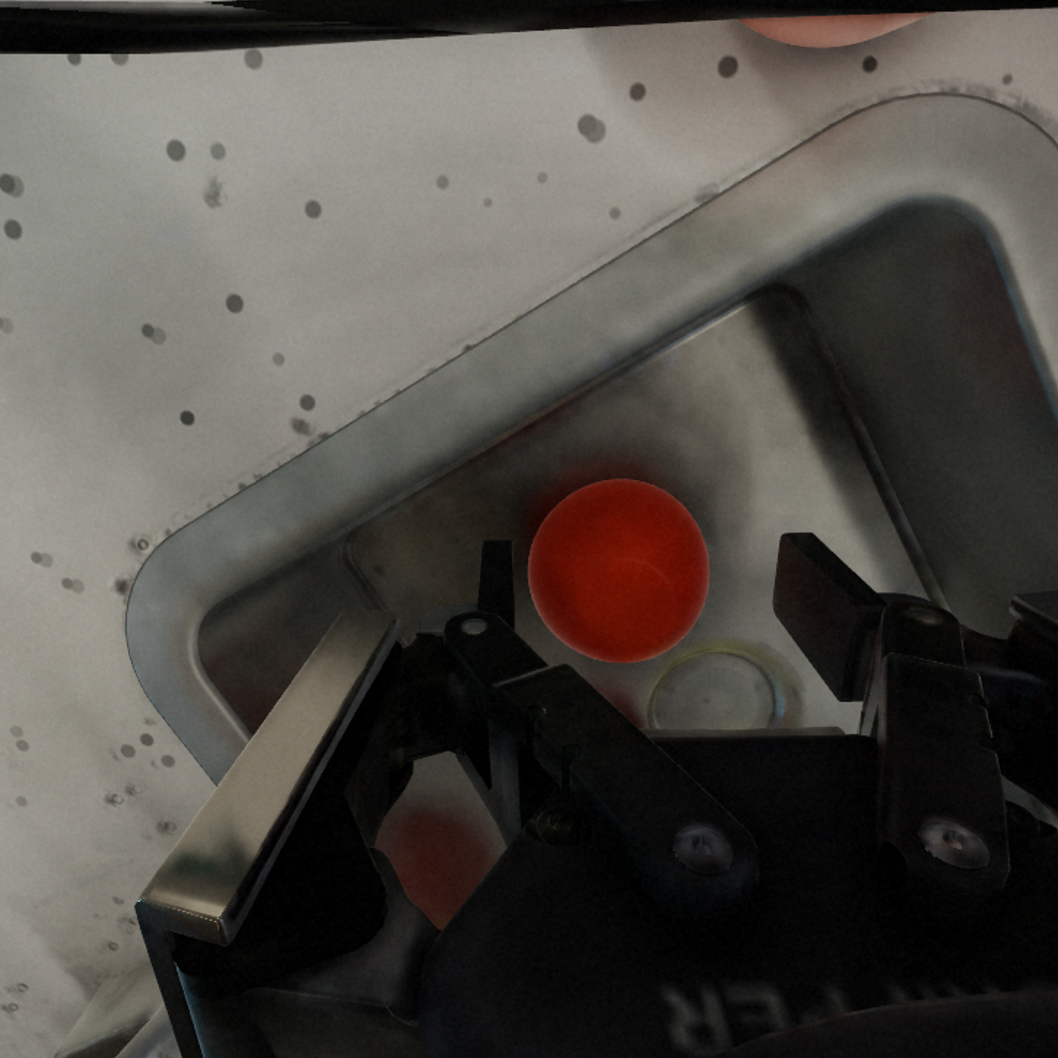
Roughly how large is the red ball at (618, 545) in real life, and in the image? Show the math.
True span ≈ 4.5 cm
Endpoints: (618, 478), (618, 662)
Span in pixels = 662 - 478 = 184 px
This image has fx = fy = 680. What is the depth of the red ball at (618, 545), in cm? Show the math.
Distance = focal length × true span / span in pixels = 680 × 4.5 / 184 = 16.6 cm
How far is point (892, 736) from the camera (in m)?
0.083
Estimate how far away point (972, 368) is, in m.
0.125
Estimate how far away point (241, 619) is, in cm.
15.0
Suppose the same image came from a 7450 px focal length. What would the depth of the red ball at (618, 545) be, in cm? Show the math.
Distance = focal length × true span / span in pixels = 7450 × 4.5 / 184 = 182.2 cm
